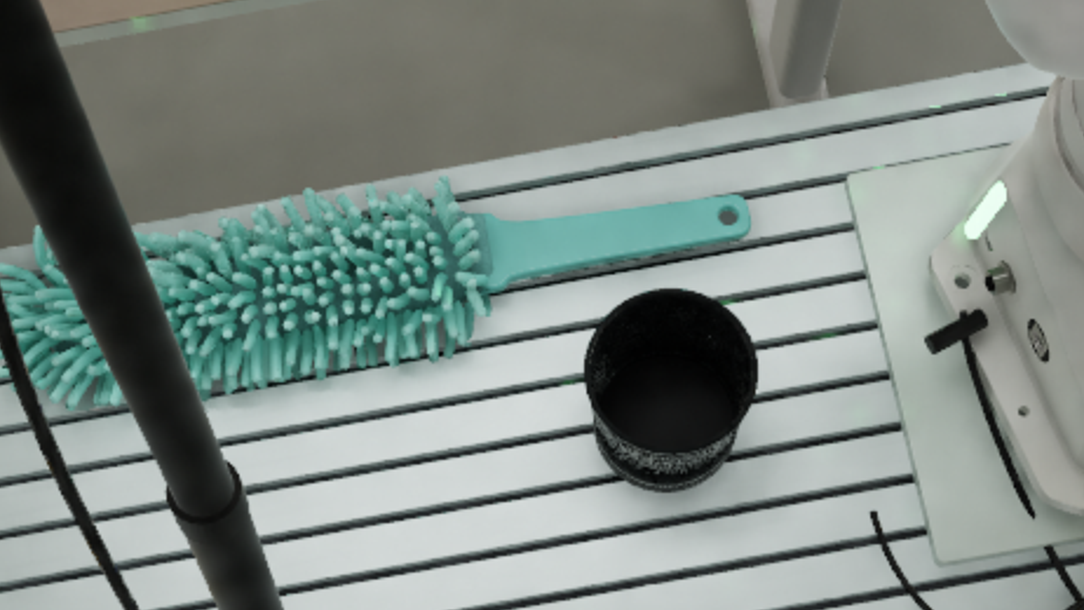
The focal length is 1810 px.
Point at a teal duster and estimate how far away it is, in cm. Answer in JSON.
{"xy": [324, 303], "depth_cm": 96.7}
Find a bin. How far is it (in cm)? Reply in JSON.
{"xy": [681, 353], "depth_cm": 98.3}
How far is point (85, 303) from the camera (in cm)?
47.1
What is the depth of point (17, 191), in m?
1.831
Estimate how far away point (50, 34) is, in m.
0.380
